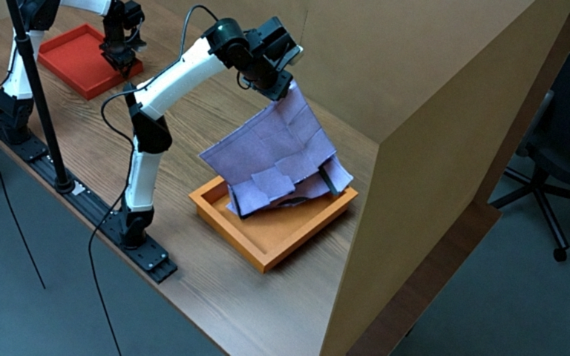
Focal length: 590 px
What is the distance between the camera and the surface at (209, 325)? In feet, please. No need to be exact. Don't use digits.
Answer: Four feet
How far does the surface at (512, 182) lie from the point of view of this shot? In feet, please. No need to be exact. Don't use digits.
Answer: Nine feet
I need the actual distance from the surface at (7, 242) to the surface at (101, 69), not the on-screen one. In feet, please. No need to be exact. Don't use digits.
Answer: Three feet
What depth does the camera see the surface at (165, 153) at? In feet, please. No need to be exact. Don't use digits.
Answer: Six feet
